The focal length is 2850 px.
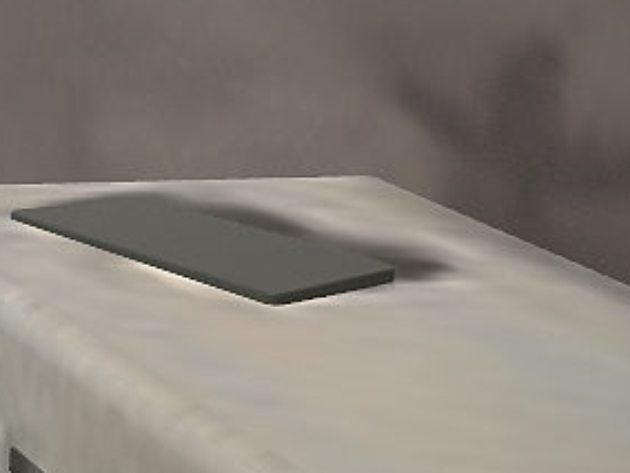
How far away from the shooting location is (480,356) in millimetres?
273

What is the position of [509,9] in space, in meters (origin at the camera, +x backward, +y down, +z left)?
(-0.347, -0.027, -0.024)

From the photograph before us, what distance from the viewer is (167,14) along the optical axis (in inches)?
16.50

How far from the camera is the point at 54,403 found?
271mm

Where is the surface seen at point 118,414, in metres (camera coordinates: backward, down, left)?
(-0.257, 0.016, 0.018)

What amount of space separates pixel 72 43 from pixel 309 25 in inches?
2.36

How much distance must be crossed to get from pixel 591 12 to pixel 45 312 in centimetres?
8.5

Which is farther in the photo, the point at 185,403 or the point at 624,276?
the point at 624,276

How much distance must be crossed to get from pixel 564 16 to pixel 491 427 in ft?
0.323

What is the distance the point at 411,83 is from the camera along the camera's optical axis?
370mm

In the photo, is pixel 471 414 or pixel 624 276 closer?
pixel 471 414

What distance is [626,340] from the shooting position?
283mm

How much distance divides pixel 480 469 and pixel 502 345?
0.044m

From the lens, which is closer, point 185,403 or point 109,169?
point 185,403

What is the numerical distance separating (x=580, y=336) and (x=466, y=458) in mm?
48

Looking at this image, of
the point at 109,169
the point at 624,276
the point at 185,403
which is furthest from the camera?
the point at 109,169

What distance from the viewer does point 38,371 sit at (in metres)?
0.275

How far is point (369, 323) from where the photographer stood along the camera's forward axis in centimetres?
28.3

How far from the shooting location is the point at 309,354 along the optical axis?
26.9 centimetres

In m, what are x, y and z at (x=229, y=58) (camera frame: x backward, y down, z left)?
(-0.408, -0.025, 0.012)

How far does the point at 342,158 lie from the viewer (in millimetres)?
387

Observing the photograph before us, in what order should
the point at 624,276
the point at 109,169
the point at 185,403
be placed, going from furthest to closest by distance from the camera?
the point at 109,169 → the point at 624,276 → the point at 185,403

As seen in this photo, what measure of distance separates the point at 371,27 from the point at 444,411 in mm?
133
